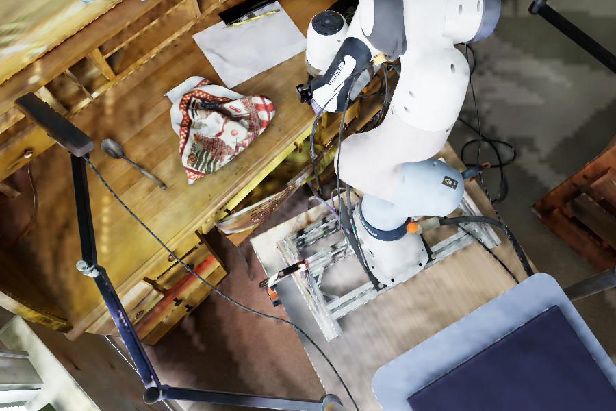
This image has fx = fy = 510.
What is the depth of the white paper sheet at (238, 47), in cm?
154.1
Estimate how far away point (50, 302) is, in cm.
119.7
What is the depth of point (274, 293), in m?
1.302
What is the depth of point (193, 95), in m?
1.391
